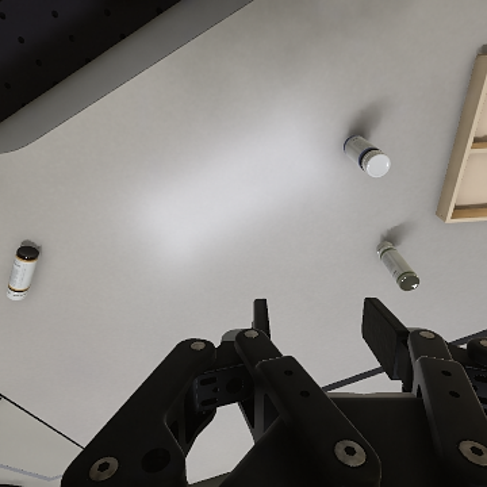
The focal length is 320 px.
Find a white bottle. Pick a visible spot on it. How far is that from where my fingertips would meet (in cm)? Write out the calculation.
Where the fingertips would meet: at (313, 313), depth ≈ 16.6 cm
White bottle: at (23, 267), depth ≈ 40.2 cm
Ahead = object depth − fingertip depth = 40.2 − 16.6 = 23.6 cm
Right of the fingertips ≈ -32.2 cm
Down from the fingertips ≈ -0.6 cm
Total distance = √(ahead² + right² + down²) = √(23.6² + (-32.2)² + (-0.6)²) = 39.9 cm
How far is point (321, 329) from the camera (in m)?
0.51
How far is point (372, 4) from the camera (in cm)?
30.1
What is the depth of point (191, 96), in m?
0.33
